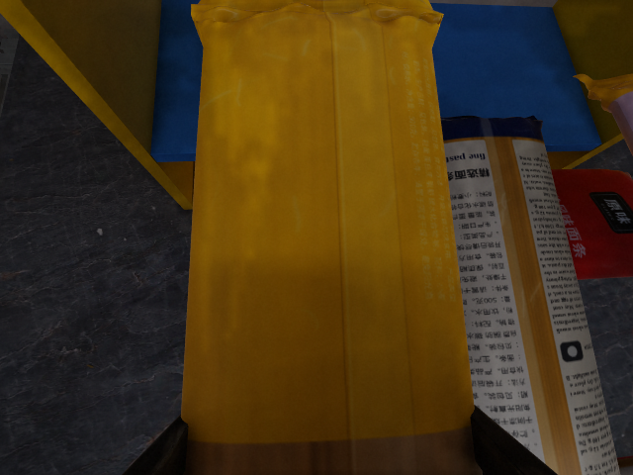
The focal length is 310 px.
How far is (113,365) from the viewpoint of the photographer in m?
0.390

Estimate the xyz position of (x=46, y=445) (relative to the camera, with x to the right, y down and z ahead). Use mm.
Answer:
(-299, 232, 364)

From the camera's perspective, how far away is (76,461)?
361 millimetres

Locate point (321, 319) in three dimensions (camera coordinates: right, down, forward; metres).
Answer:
(0.002, 0.020, 0.076)

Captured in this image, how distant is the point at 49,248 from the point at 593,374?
1.825ft

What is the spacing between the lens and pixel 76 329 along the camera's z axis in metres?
0.399

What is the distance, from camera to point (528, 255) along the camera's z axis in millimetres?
153

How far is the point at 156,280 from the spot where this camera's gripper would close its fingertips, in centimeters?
39.2

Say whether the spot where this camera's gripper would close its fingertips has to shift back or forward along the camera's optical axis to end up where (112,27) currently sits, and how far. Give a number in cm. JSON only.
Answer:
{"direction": "forward", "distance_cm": 16.6}

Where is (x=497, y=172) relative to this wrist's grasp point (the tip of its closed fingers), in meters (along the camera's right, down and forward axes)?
(0.092, -0.084, 0.072)

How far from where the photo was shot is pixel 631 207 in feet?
0.652

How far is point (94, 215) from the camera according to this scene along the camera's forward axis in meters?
0.440

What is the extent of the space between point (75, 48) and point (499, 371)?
0.310 meters

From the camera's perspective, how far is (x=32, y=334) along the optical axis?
0.394 metres

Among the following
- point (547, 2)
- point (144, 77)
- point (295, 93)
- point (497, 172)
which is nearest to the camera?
point (295, 93)

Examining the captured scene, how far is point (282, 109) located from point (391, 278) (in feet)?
0.183

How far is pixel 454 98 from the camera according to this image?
356 mm

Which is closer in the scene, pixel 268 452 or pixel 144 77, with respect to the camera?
pixel 268 452

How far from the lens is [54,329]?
0.398 metres

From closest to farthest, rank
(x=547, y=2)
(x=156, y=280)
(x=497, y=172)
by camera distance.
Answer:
(x=497, y=172), (x=156, y=280), (x=547, y=2)

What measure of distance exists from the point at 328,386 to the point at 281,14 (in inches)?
4.26

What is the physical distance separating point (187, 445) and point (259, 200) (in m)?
0.061

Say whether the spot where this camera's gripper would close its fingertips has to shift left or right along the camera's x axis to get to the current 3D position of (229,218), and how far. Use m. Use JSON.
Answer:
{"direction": "left", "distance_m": 0.026}

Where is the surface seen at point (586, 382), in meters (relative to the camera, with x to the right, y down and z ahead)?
(0.128, 0.069, 0.144)

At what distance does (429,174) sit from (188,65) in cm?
34.9

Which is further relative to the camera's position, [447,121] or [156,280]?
[156,280]

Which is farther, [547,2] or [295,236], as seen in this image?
[547,2]
